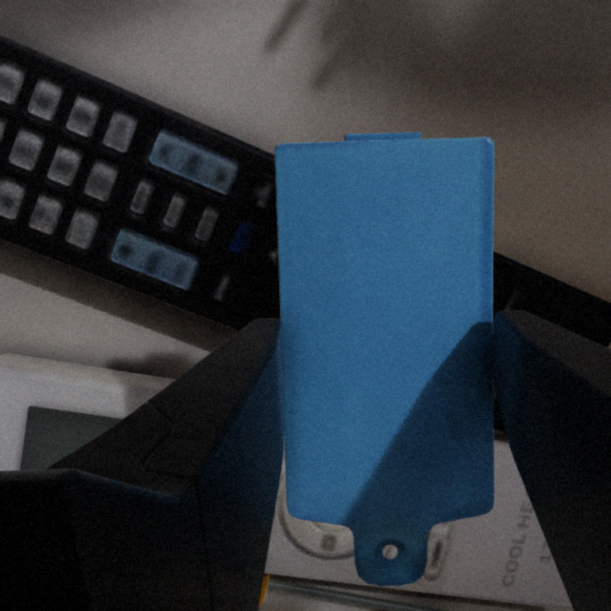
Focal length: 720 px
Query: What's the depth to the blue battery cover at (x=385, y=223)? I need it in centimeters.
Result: 11.1
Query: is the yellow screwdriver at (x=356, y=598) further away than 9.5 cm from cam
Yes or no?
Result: Yes
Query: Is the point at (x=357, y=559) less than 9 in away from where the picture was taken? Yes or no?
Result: Yes
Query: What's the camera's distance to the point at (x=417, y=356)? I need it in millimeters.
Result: 113
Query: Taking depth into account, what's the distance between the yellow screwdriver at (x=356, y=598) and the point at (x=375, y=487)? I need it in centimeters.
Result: 13.2
